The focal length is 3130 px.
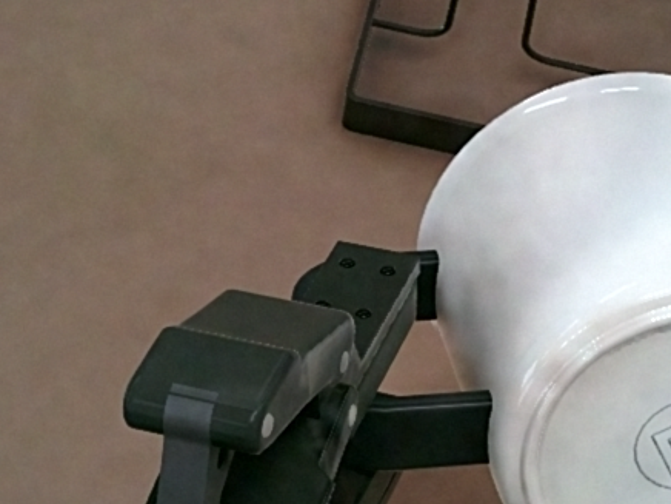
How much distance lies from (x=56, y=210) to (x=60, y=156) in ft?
0.066

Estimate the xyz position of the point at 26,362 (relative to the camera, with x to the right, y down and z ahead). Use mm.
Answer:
(-88, 32, 901)

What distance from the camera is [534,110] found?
0.708 meters

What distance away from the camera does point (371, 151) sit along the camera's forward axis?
0.955 metres

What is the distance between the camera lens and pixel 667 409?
26.16 inches

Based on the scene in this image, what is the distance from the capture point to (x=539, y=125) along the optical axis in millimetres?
703

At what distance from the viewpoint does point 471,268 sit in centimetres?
69.3

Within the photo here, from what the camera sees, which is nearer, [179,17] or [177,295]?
[177,295]

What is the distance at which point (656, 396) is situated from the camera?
662mm

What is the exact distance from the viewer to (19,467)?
88.0cm

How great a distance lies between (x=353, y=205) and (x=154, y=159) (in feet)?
0.202

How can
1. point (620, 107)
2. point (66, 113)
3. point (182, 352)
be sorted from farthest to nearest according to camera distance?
point (66, 113)
point (620, 107)
point (182, 352)

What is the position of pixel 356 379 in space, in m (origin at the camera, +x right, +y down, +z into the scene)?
(0.004, 0.026, 0.647)

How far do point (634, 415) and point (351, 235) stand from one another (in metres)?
0.281

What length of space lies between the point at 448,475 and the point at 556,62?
14.6cm

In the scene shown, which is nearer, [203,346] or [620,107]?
[203,346]

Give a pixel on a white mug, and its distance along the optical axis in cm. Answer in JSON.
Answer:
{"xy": [610, 261], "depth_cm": 65.8}

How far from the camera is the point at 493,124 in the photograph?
0.711 meters
